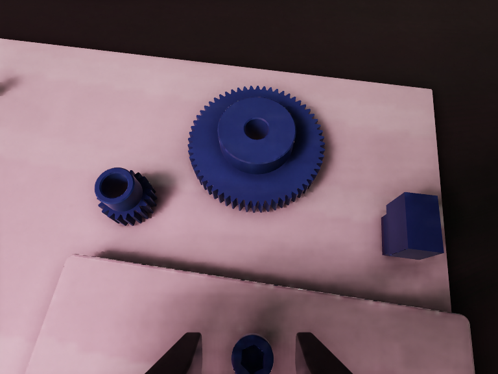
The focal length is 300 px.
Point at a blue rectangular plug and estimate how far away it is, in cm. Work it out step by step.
Pixel: (411, 221)
Opposite edges: (411, 192), (413, 259)
Apparent span = sqrt((413 - 411)**2 + (259 - 192)**2) = 67 px
True span ~ 2.5 cm
Depth = focal length * true span / apparent span = 300 * 2.5 / 67 = 11.2 cm
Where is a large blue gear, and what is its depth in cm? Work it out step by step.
Pixel: (278, 143)
Opposite edges: (197, 119), (315, 178)
Apparent span = sqrt((315 - 197)**2 + (178 - 119)**2) = 132 px
True span ~ 6.1 cm
Depth = focal length * true span / apparent span = 300 * 6.1 / 132 = 13.9 cm
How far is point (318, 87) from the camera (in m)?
0.163
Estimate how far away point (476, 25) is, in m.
0.187
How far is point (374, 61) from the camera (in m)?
0.177
